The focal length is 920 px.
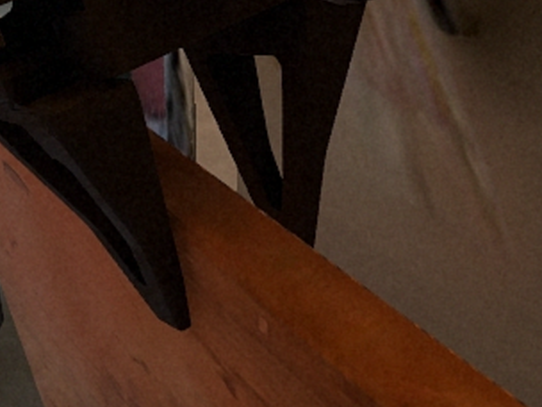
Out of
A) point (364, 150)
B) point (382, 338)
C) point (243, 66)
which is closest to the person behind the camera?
point (382, 338)

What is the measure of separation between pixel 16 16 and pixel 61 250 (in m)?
0.108

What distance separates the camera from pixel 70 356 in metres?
0.387

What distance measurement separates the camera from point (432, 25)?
0.372 meters

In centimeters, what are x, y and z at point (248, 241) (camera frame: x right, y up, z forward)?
(-0.5, -0.9, 21.2)

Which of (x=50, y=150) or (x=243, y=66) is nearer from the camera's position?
(x=50, y=150)

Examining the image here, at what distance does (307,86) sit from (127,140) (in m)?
0.051

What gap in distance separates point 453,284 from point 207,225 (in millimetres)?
215

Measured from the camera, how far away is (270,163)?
0.262 m

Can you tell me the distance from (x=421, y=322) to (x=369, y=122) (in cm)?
9.7

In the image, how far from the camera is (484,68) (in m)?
0.358

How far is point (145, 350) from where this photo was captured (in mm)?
288

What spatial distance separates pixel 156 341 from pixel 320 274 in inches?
3.54

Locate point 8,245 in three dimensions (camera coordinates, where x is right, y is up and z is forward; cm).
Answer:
(-11.6, -1.8, 39.5)

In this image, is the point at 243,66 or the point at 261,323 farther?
the point at 243,66

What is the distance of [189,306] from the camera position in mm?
235

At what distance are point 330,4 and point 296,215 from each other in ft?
0.198

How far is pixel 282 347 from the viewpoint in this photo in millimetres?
198

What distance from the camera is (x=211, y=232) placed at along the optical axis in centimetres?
21.6

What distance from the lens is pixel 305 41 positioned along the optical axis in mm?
217

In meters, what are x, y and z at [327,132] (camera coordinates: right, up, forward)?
(0.014, 0.018, 0.237)

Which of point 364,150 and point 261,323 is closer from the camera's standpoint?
point 261,323

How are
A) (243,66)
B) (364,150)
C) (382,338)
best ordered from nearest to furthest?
(382,338)
(243,66)
(364,150)
